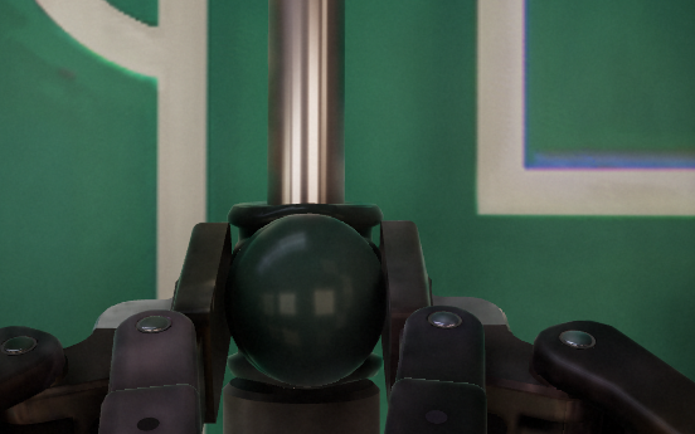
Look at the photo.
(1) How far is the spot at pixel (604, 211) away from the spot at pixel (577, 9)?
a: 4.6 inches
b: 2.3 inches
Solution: b
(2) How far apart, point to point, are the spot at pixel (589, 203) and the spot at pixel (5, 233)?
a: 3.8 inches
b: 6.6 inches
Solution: b
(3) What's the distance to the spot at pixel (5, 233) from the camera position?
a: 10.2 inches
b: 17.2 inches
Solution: a
